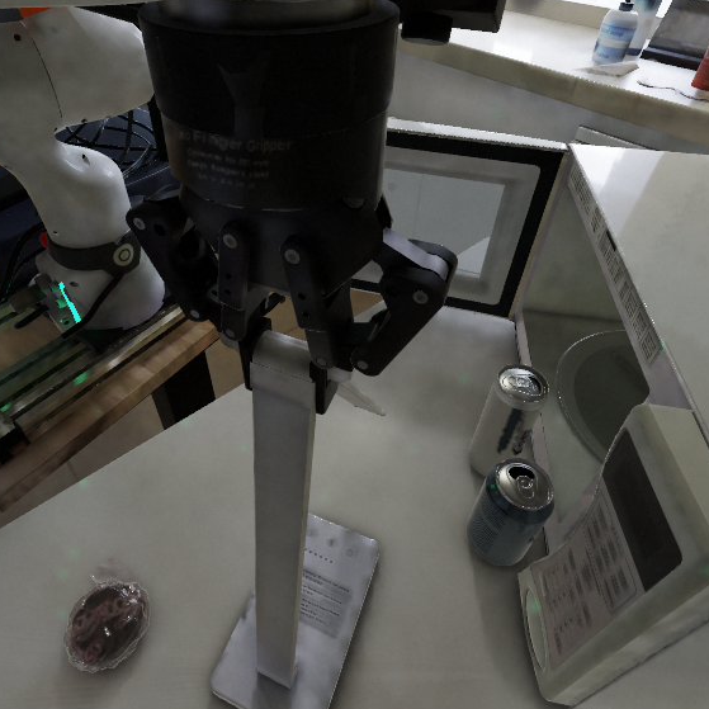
sensor-to-white desk lamp at 297,601 distance - 14 inches
sensor-to-soap bottle at 620,20 distance - 45 inches
sensor-to-short blue can at 507,509 distance - 19 inches
sensor-to-tall silver can at 491,438 distance - 23 inches
sensor-to-pixel 256,526 distance - 13 inches
sensor-to-wrapped snack at 95,642 distance - 18 inches
pixel 618,320 depth (from camera) - 30 inches
distance from the white desk lamp at 297,601 to the wrapped snack at 95,642 - 9 inches
